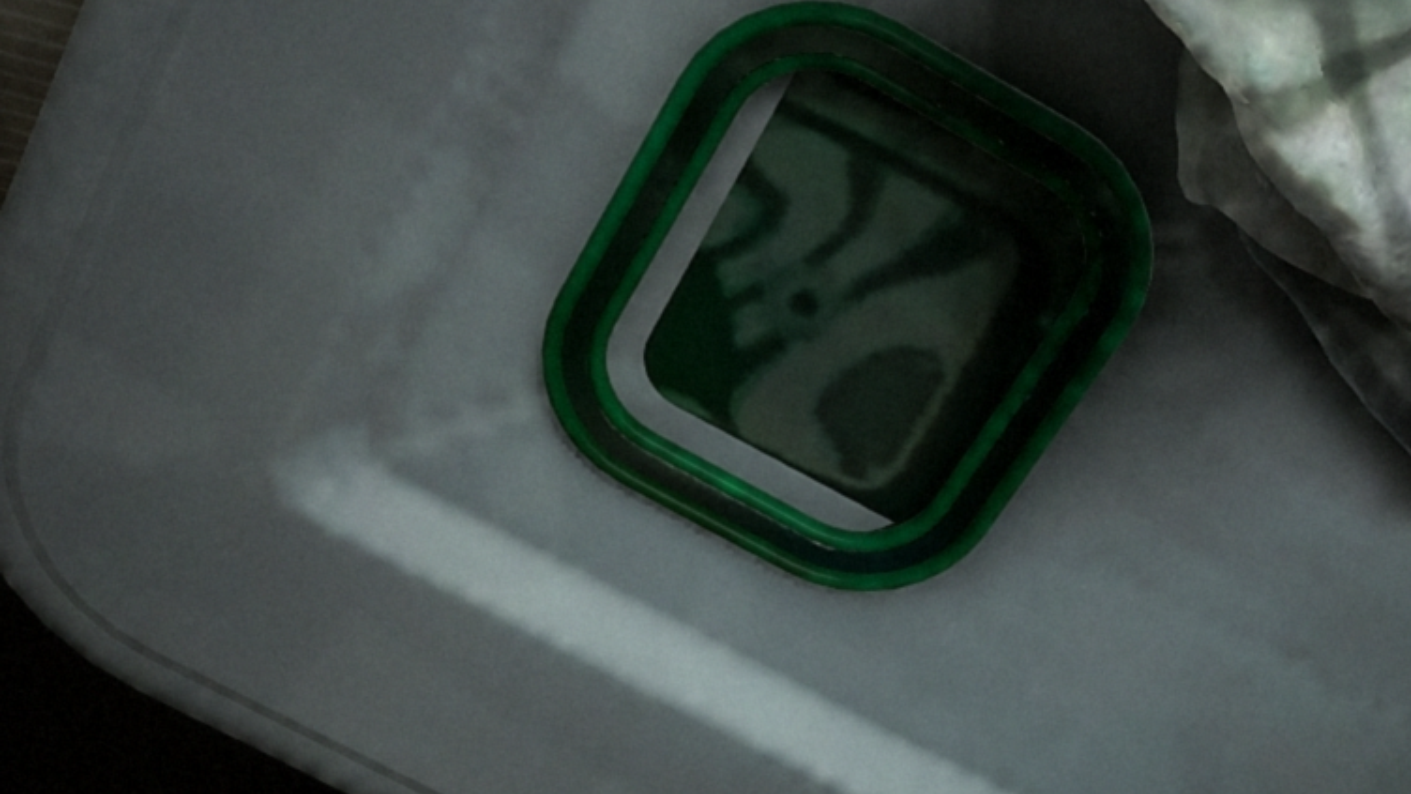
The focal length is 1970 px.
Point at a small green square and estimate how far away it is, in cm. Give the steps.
Pixel: (903, 312)
Edge pixels: (624, 174), (1063, 426)
Size in the image = sqrt((1063 - 624)**2 + (426 - 174)**2) = 506 px
Real size ~ 7.8 cm
Distance = focal length * real size / size in the image = 1970 * 7.8 / 506 = 30.4 cm
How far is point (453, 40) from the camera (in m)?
0.281
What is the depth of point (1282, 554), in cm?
32.0
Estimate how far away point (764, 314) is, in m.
0.307
